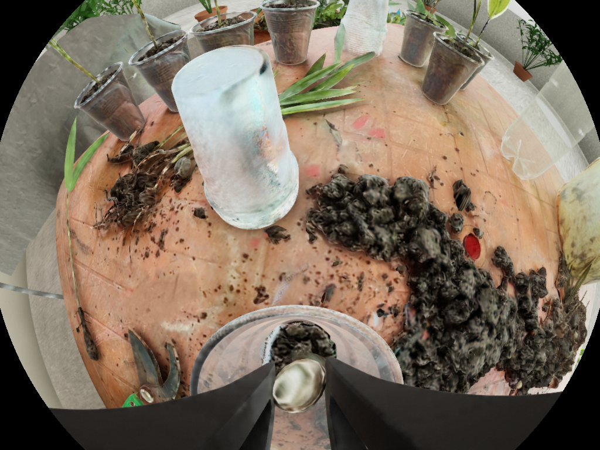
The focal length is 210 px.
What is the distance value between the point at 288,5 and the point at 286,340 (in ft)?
1.14

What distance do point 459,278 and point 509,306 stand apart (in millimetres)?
74

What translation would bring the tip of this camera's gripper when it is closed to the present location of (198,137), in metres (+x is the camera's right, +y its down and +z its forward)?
(-0.045, -0.094, 0.018)

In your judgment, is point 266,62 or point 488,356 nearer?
point 266,62

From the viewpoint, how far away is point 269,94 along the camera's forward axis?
7.9 centimetres

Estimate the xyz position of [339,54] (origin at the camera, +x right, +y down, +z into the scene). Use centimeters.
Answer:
(4.8, -20.7, 20.0)

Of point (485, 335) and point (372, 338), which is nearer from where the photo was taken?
point (372, 338)

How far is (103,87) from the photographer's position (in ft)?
0.38

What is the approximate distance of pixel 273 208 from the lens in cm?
14.4

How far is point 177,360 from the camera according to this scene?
0.12m

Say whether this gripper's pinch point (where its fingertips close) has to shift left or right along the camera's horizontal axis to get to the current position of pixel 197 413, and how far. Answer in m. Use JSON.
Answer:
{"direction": "left", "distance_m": 0.016}

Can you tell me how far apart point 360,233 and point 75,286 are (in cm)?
29.7

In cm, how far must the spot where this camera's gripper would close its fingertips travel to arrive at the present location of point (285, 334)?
4.8

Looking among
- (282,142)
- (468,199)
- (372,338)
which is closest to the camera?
(372,338)

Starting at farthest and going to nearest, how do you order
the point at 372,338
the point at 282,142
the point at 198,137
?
the point at 282,142 → the point at 198,137 → the point at 372,338

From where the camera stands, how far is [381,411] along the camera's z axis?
0.066 ft

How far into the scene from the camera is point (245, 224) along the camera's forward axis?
15.0 centimetres

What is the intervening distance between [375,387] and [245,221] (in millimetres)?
130

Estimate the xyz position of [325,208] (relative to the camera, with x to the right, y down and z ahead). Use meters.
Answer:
(0.019, -0.013, 0.160)

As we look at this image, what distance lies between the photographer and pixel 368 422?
0.02m

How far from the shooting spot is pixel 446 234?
0.15 metres

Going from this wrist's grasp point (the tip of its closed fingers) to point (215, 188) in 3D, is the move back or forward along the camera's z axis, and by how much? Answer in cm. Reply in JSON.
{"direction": "forward", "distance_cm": 5.5}

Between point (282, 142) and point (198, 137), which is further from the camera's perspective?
point (282, 142)

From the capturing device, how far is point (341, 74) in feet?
0.63

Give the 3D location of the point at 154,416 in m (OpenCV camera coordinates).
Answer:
(-0.020, 0.026, 0.016)

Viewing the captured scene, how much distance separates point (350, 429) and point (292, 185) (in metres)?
0.14
